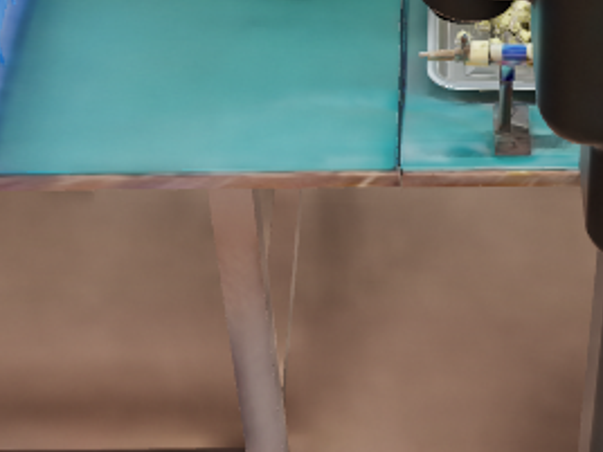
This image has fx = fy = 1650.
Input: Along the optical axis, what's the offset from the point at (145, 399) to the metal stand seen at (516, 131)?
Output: approx. -2.3 feet
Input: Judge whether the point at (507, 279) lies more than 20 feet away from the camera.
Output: no
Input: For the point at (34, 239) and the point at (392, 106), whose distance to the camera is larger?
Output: the point at (34, 239)
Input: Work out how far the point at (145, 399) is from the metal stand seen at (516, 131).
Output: approx. 3.0 feet
